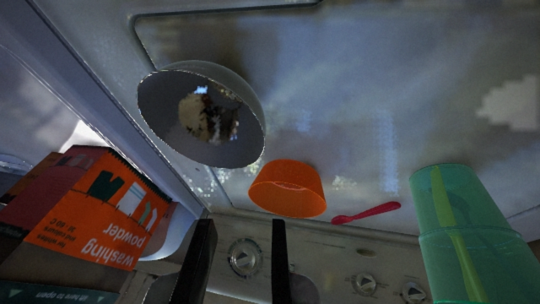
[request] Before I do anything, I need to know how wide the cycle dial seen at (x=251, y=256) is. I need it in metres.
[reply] 0.068
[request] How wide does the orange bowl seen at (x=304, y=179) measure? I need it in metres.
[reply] 0.099
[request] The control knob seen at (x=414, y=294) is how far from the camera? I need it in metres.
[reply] 0.409
